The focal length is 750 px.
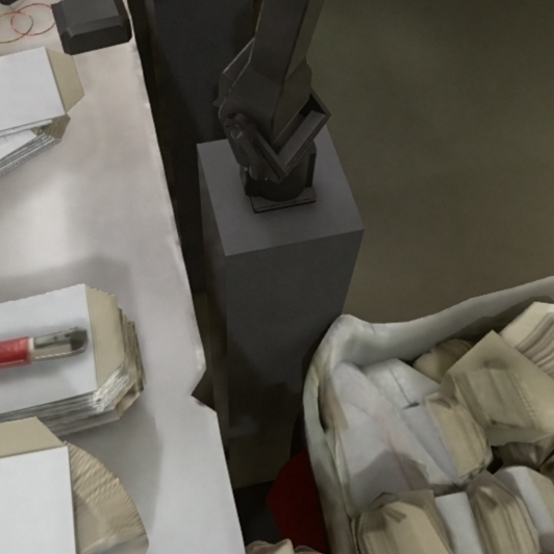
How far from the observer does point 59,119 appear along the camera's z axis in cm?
77.6

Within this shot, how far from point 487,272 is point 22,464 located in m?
1.473

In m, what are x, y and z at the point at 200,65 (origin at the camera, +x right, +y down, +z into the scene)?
(-0.116, -0.322, 1.125)

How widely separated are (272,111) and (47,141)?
0.272 meters

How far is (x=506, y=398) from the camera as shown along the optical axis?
90.7cm

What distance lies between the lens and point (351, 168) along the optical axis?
1.938 metres

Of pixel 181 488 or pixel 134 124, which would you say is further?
pixel 134 124

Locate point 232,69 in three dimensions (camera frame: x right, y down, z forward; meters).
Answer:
(-0.038, -0.176, 0.628)

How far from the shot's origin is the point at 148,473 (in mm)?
613

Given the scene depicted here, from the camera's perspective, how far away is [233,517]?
1.971 ft

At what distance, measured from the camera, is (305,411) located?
0.889 metres

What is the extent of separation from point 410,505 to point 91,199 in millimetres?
481

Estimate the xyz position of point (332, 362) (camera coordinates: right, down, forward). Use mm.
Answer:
(69, 107, 952)

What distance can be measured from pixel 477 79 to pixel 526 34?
24.7 cm

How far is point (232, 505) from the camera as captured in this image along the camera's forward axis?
0.605 metres

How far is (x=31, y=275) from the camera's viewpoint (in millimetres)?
695

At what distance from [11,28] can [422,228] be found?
121.8cm

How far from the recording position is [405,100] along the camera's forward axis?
2.059 meters

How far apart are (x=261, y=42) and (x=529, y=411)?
558 mm
